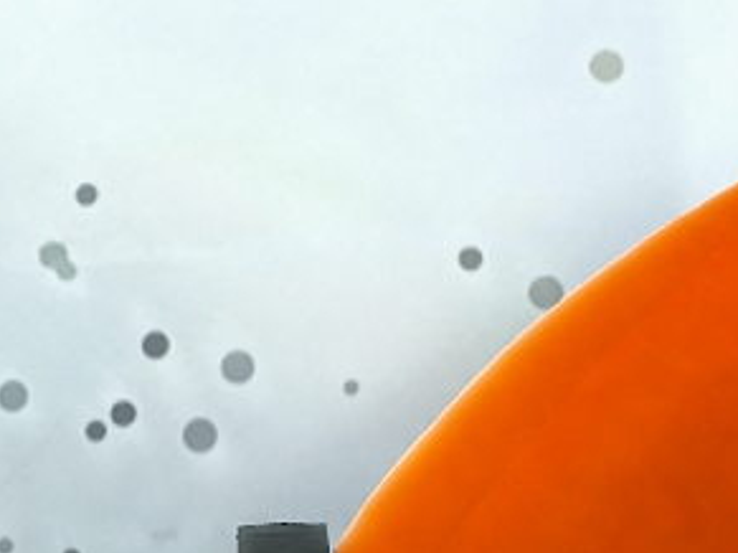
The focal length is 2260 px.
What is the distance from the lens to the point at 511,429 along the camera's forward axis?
14.8cm

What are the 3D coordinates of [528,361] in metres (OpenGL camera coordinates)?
(0.011, -0.006, -0.152)

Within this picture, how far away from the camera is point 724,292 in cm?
15.0

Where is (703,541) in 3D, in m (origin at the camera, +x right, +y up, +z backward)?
(0.021, -0.016, -0.143)

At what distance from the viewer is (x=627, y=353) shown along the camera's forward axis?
148mm

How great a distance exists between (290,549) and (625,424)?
2.6 cm

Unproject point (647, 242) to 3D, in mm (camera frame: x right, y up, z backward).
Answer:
(19, 2, -157)

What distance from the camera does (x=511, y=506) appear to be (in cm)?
14.5

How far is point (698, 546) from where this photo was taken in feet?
0.468

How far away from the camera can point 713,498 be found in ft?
0.471

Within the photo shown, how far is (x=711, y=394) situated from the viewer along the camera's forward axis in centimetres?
14.6

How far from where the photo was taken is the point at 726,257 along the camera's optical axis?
0.151 metres

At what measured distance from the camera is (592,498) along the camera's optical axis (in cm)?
14.4
